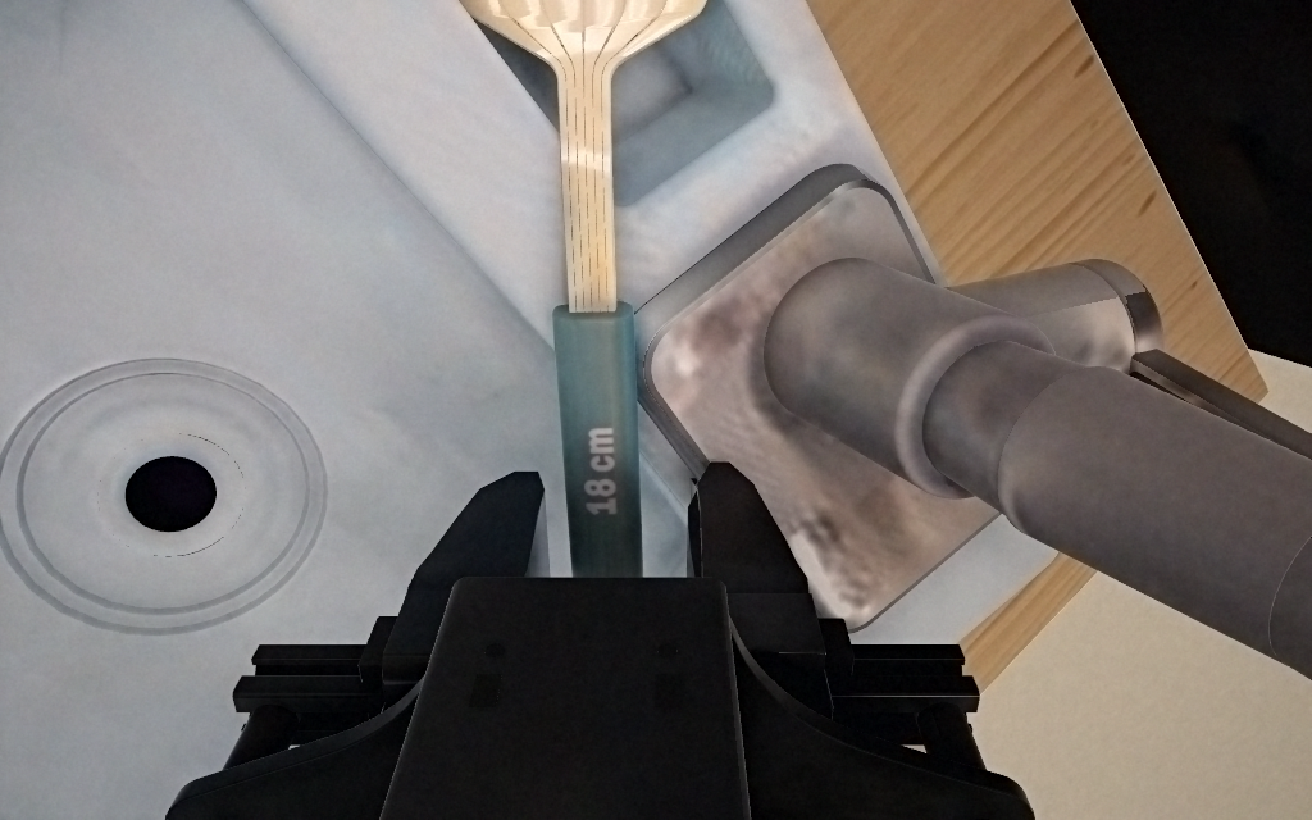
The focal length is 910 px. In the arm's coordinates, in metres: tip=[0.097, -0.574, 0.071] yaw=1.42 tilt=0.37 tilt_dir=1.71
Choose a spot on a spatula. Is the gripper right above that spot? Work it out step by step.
Spatula: pixel (584, 71)
Where the gripper would land: (605, 510)
Gap right in the image ≈ -0.003 m
Gap up in the image ≈ 0.078 m
Image right, in the arm's axes = (cos(yaw), sin(yaw)) = (cos(1.42), sin(1.42)) = (0.150, 0.989)
Image up, in the arm's axes = (-sin(yaw), cos(yaw)) = (-0.989, 0.150)
Move = gap right · image right + gap up · image up = -0.003 · (0.150, 0.989) + 0.078 · (-0.989, 0.150) = (-0.078, 0.009) m
Goal = tip + move = (0.097, -0.574) + (-0.078, 0.009) = (0.019, -0.565) m
Distance to move = √((-0.078)² + 0.009²) = 0.079 m
Lined up (within 0.02 m)? 0.079 ≥ 0.02, so no
